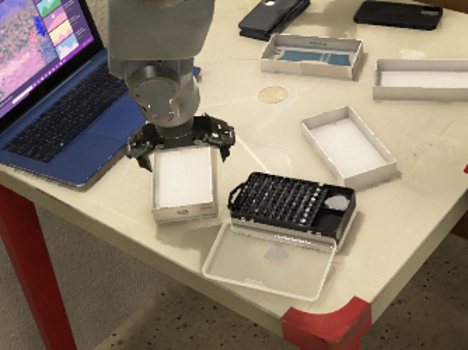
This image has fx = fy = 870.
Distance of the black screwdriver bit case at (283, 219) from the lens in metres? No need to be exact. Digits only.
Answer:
1.2
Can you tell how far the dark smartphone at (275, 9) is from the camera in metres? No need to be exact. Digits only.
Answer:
1.7
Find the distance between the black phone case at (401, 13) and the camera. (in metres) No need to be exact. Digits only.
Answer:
1.6
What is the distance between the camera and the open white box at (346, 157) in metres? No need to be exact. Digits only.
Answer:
1.3
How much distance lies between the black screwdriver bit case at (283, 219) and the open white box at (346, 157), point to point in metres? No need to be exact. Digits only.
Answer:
0.2
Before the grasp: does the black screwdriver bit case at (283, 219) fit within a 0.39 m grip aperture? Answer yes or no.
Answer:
yes
